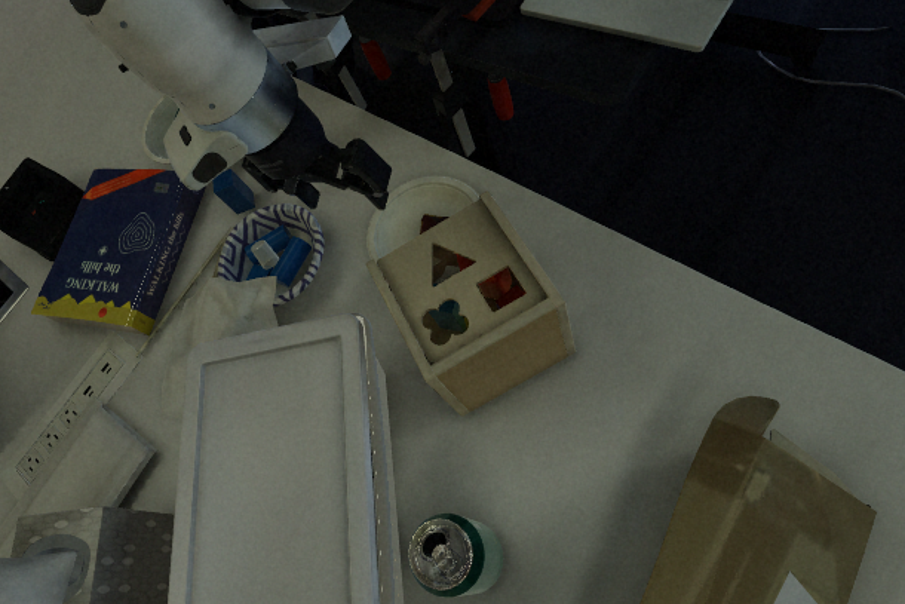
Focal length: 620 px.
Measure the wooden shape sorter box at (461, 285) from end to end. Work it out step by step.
Real size ≈ 18.7 cm
Edges: (428, 230), (520, 383)
Size in pixels = √((520 − 428)² + (383 − 230)²) = 179 px
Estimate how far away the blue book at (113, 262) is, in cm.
90.0
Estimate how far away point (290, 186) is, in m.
0.645
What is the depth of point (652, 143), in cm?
155.5
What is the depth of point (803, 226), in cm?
135.8
